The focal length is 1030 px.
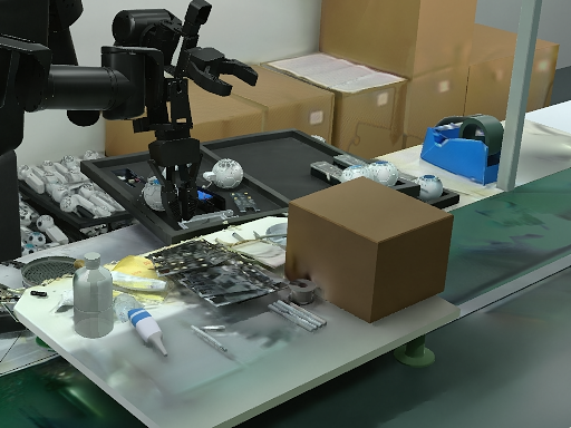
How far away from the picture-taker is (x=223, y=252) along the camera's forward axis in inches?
69.08

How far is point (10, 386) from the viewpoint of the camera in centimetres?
153.9

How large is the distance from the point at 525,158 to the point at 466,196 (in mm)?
341

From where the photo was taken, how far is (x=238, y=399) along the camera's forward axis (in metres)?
1.388

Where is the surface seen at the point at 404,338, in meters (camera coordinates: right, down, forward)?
(0.181, 0.190, 1.566)

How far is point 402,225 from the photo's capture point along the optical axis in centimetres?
159.4

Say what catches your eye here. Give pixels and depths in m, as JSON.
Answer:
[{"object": "cardboard carton", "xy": [365, 268], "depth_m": 1.565}, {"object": "blue tape dispenser", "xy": [457, 148], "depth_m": 2.447}, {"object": "silver-grey sticks", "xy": [302, 314], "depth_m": 1.591}, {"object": "circuit board panel", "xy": [219, 279], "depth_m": 1.635}]

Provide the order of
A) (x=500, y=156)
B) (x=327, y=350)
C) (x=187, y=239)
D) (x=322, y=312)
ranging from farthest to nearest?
(x=500, y=156) > (x=187, y=239) > (x=322, y=312) > (x=327, y=350)

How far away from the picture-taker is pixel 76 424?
145.9 cm

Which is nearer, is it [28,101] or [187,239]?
[28,101]

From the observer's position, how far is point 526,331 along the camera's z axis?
1.775 metres

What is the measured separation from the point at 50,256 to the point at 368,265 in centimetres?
65.3

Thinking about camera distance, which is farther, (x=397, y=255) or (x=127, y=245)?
(x=127, y=245)

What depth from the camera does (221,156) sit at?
2.290 meters

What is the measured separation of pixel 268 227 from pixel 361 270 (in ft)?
1.198

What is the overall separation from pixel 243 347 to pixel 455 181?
3.488 feet

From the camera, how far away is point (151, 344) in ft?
4.928

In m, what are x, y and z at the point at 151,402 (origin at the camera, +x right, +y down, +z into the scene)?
(-0.179, 0.252, 1.369)
